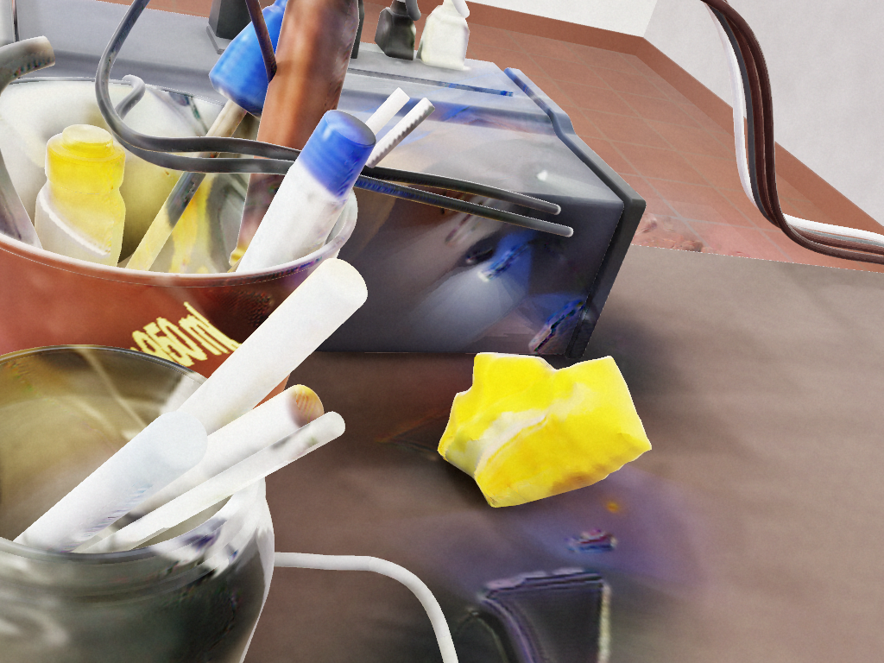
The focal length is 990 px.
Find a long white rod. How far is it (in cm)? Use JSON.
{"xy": [338, 289], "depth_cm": 19.8}
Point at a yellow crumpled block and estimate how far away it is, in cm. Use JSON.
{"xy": [569, 426], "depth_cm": 35.4}
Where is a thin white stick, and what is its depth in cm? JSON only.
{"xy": [248, 473], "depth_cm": 20.5}
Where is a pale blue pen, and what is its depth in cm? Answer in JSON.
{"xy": [132, 482], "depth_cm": 14.7}
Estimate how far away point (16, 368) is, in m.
0.228
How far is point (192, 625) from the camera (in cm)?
20.2
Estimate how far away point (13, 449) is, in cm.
24.9
